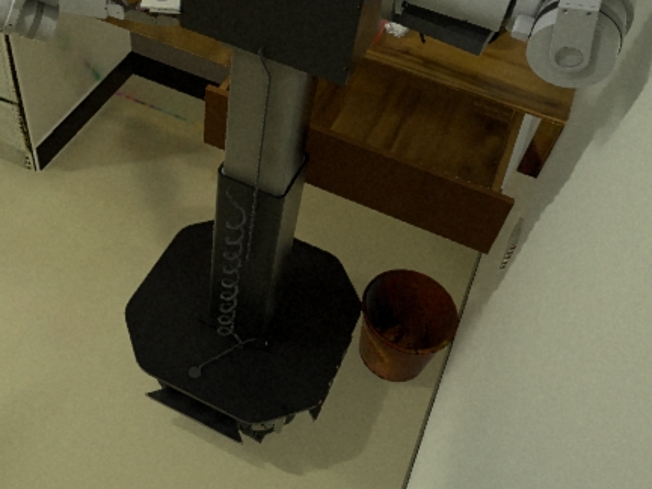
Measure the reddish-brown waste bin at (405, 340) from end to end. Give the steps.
True size ≈ 29.4 cm
Edges: (362, 359), (438, 283)
Size in the image = √((438 - 362)² + (359 - 283)²) = 107 px
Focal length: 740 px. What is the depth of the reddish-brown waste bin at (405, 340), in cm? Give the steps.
Depth = focal length · true size / size in the image = 740 · 29.4 / 107 = 203.3 cm
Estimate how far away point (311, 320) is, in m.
1.799
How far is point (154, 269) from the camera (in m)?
1.866
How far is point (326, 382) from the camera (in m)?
1.691
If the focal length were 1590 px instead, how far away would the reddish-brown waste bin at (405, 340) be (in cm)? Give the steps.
Depth = focal length · true size / size in the image = 1590 · 29.4 / 107 = 436.9 cm
